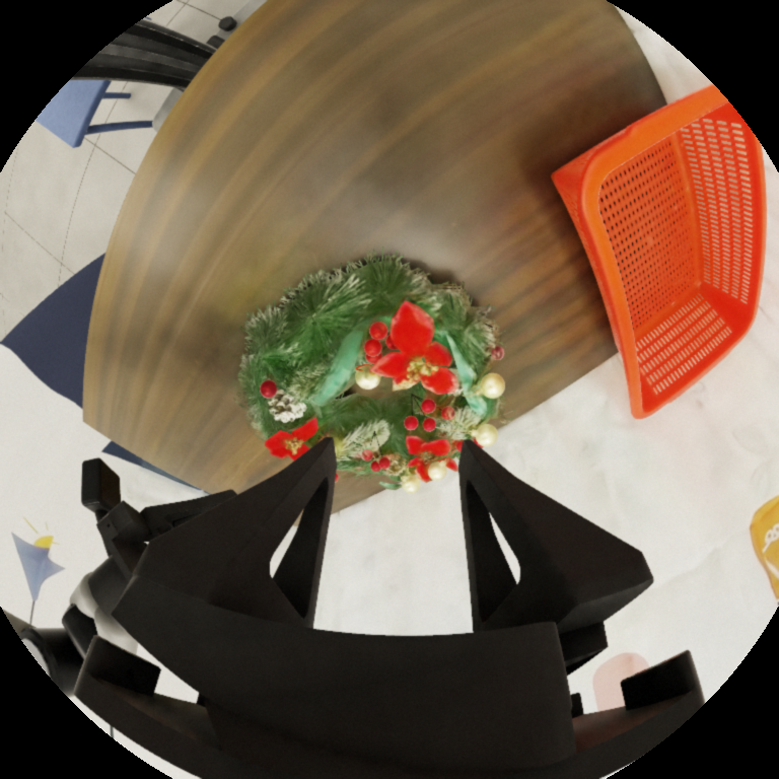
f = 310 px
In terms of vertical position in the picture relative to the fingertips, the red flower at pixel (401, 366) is further up.
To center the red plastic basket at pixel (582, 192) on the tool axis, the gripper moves 10.3 centimetres right and 11.0 centimetres up.
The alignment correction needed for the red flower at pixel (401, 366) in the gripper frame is 0.2 centimetres right and 3.6 centimetres down.
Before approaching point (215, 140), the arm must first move 15.5 centimetres left and 17.2 centimetres up.
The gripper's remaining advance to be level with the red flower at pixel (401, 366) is 14.4 centimetres.
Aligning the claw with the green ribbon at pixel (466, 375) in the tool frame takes 6.3 centimetres right and 5.5 centimetres down.
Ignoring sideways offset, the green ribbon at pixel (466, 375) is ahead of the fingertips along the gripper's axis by 16.6 centimetres.
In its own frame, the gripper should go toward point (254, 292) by 14.5 centimetres left and 2.0 centimetres up.
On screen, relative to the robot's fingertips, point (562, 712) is lower.
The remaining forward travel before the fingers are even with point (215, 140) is 16.0 centimetres.
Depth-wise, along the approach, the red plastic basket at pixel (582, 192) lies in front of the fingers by 8.2 centimetres.
